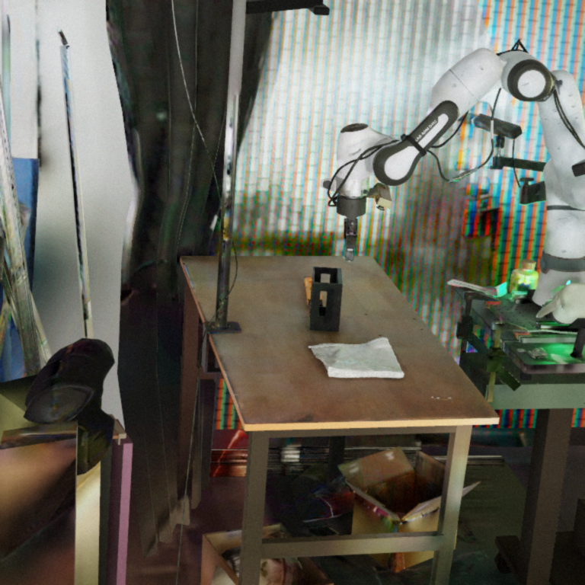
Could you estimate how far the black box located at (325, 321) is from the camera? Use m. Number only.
3.65

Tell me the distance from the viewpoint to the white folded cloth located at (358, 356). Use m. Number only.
3.47

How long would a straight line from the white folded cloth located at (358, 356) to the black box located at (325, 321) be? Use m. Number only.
0.21

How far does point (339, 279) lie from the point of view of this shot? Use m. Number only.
3.64

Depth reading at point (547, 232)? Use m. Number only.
3.68

